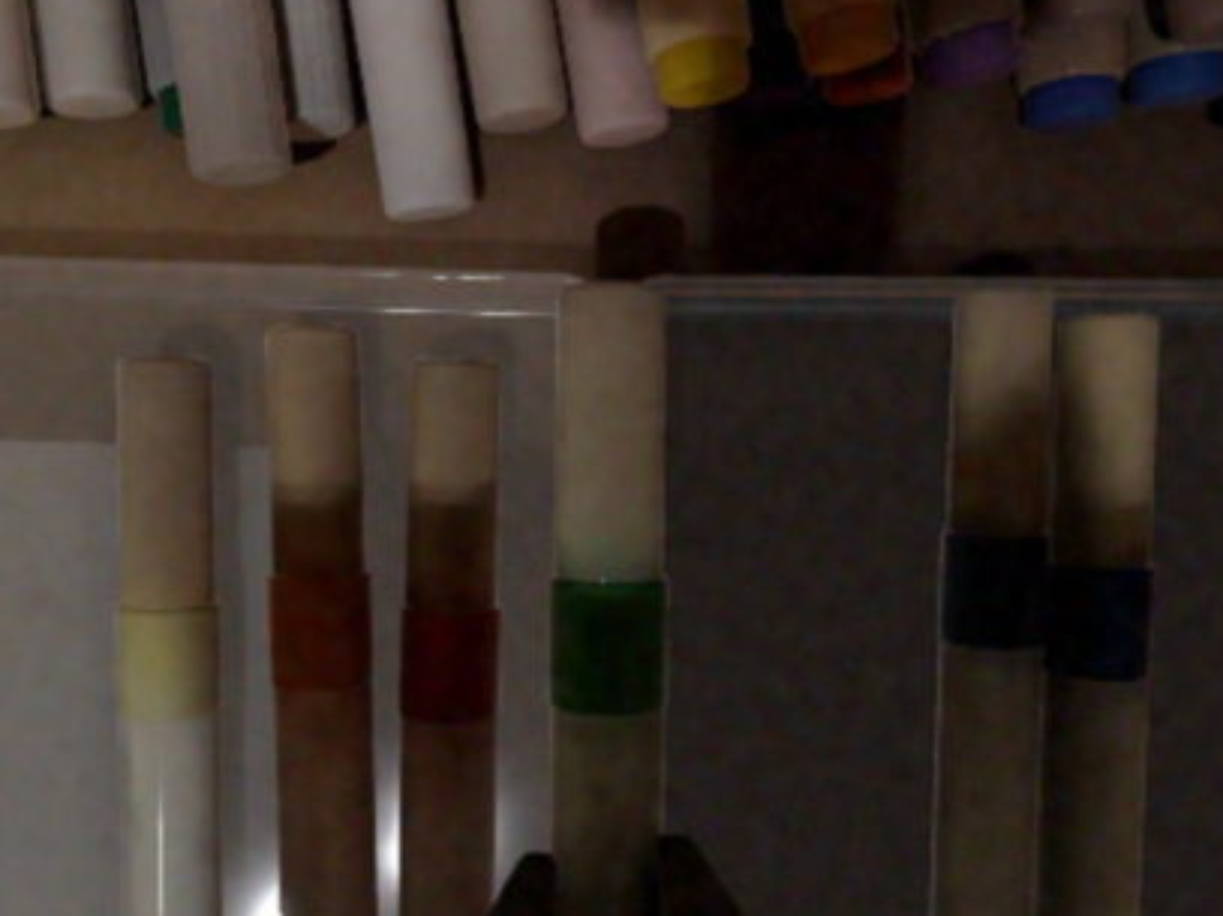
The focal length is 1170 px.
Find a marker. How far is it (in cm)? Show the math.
Location: (626, 337)
Edges: (547, 660), (666, 663)
Span in pixels = √((666 − 547)² + (663 − 660)²) = 119 px
Actual span ≈ 1.1 cm
Depth = focal length × actual span / span in pixels = 1170 × 1.1 / 119 = 10.8 cm
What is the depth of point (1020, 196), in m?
0.13
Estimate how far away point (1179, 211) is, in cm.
13.0
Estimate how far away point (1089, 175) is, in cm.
13.0
